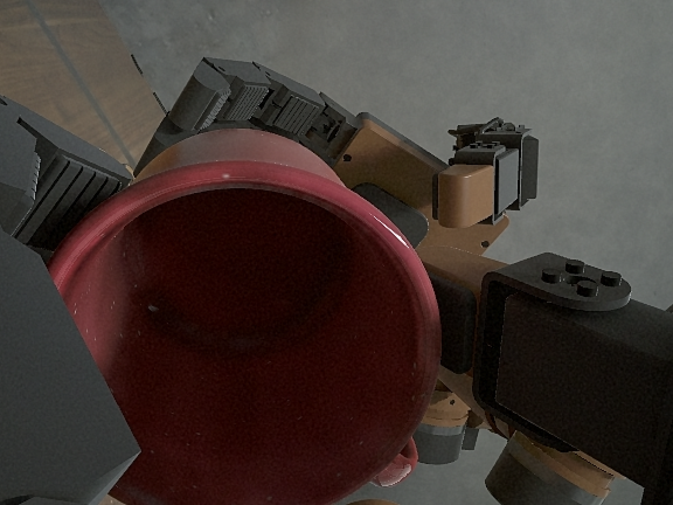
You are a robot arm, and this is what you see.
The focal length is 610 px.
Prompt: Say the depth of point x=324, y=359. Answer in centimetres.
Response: Estimated at 19.4 cm.

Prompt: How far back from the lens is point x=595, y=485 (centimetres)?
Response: 45.5 cm.

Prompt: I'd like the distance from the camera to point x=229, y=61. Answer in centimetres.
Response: Looks like 31.7 cm.

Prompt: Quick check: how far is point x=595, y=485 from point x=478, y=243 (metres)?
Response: roughly 0.203 m

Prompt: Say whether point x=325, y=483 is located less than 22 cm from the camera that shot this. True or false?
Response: true

